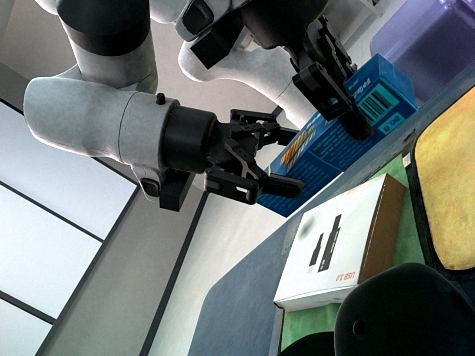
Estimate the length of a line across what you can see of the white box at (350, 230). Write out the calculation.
Actual size ≈ 18.6 cm
Opposite edges: (325, 305), (367, 181)
Apparent size = √((367 − 325)² + (305 − 181)²) = 131 px
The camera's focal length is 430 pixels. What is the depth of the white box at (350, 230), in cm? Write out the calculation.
Depth = focal length × actual size ÷ apparent size = 430 × 18.6 ÷ 131 = 61.1 cm
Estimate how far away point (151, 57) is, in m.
0.54
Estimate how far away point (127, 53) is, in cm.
49.5
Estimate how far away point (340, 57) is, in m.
0.43
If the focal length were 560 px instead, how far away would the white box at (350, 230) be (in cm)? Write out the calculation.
Depth = focal length × actual size ÷ apparent size = 560 × 18.6 ÷ 131 = 79.5 cm
